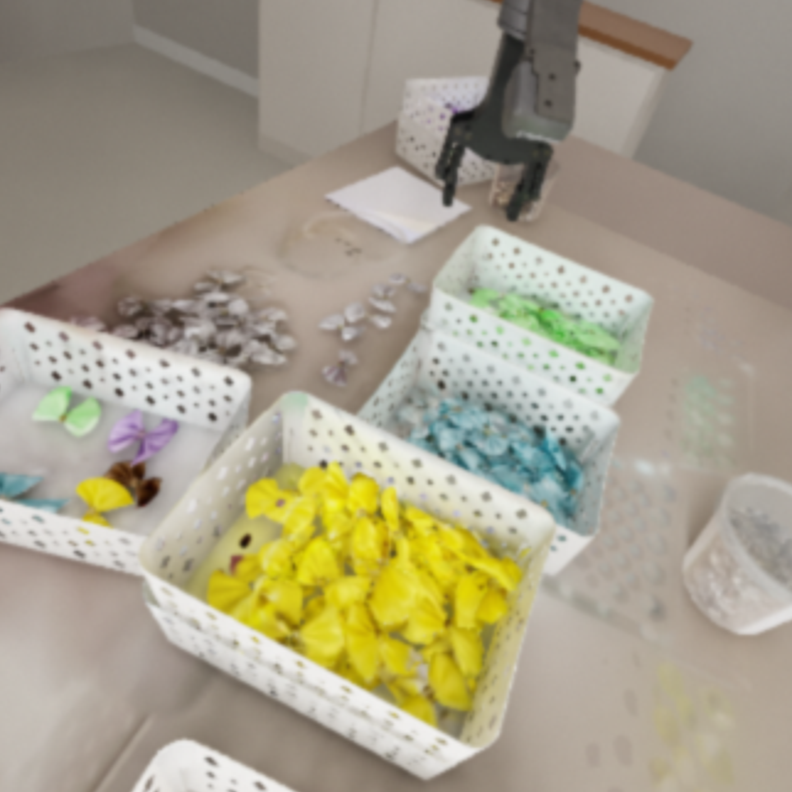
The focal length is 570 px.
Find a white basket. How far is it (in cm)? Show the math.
Location: (13, 443)
Edges: (7, 542), (62, 322)
Span in the image = √((62 − 7)² + (542 − 322)²) = 227 px
True span ≈ 14.7 cm
Depth = focal length × true span / span in the image = 570 × 14.7 / 227 = 36.9 cm
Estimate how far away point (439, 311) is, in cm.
47.2
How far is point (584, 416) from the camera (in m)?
0.47
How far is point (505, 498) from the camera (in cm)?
33.6
